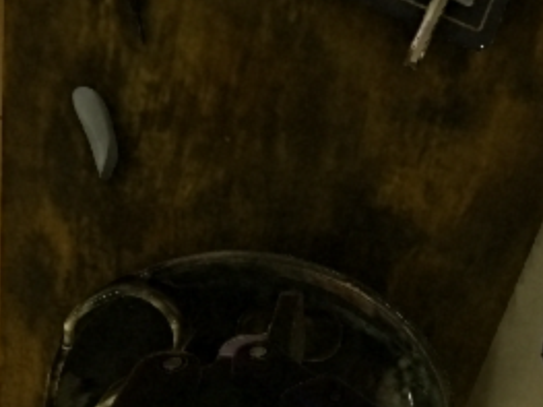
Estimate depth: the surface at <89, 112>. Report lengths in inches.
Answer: ~12.1 in.
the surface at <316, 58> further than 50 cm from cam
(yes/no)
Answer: No.
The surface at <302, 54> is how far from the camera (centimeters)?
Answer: ~29.9 cm.
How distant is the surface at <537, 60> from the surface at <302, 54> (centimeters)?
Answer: ~14.5 cm.
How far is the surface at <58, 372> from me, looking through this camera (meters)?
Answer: ~0.313 m.
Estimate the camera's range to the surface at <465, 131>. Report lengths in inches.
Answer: ~11.6 in.
